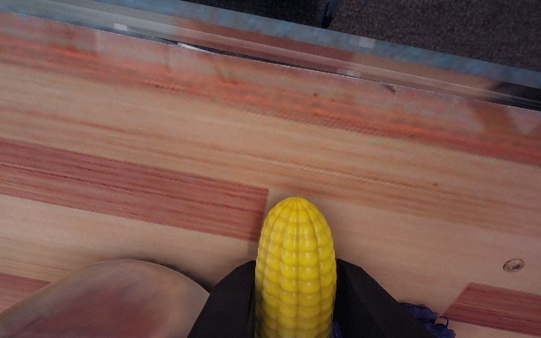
Give me the range from the camera to the spot at column 221, row 149. I need it in cm.
Answer: 7.1 cm
How far into the scene is the yellow corn cob seen at column 289, row 300, counting from the camera in cm?
Answer: 5.6 cm
When you look at this photo, can you tell me which of the two, the spot at column 532, row 334 or the spot at column 403, row 198, is positioned farther away from the camera that took it?
Answer: The spot at column 532, row 334
